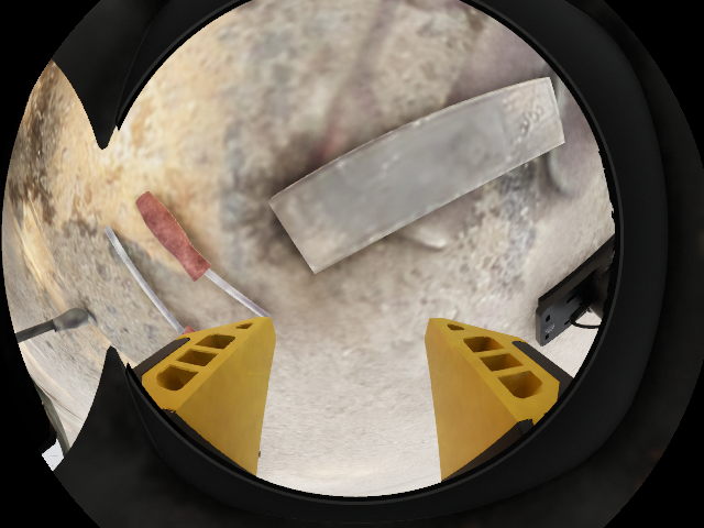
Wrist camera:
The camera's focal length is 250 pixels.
Input: is the camera less than 300 mm away from the red handled screwdriver at (121, 254)
Output: Yes.
Input: What is the depth value of the surface at (370, 162)? Use millimeters.
Output: The surface at (370, 162) lies at roughly 117 mm from the camera.
Input: How far from the camera would you say the grey flat sharpening stone at (404, 157) is? Use millimeters.
Output: The distance between the lens and the grey flat sharpening stone at (404, 157) is 117 mm.
Input: How much distance separates the camera from the surface at (431, 337)? Use millimeters.
Output: From where the picture was taken, the surface at (431, 337) is about 92 mm away.
Input: Range to the surface at (399, 195)? Use millimeters.
Output: The camera is separated from the surface at (399, 195) by 127 mm.
Input: What is the distance between the grey flat sharpening stone at (404, 157) and the red handled screwdriver at (121, 254), measured point to point? Use millimeters.
Output: Measured point to point, the grey flat sharpening stone at (404, 157) and the red handled screwdriver at (121, 254) are 202 mm apart.
Input: Compute the depth of the surface at (384, 216) in camera coordinates. Use millimeters.
Output: The surface at (384, 216) lies at roughly 132 mm from the camera.
Input: i need the depth for the surface at (120, 252)
Use millimeters.
Output: Judging by eye, the surface at (120, 252) is 129 mm from the camera.
